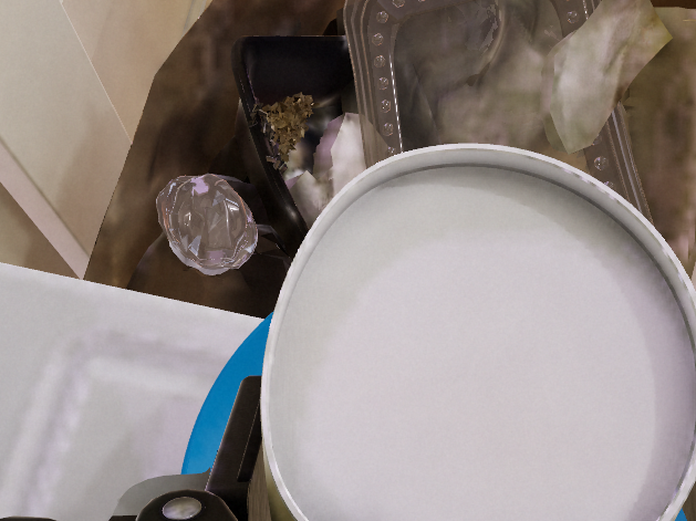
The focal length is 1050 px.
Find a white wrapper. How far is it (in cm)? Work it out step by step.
Location: (606, 55)
Endpoints: (564, 38), (628, 87)
Size in pixels = sqrt((628 - 564)**2 + (87 - 38)**2) = 81 px
Physical size ~ 4.0 cm
Distance = focal length * physical size / size in pixels = 1050 * 4.0 / 81 = 51.9 cm
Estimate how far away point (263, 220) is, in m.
0.535
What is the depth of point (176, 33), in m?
1.227
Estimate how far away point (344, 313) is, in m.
0.138
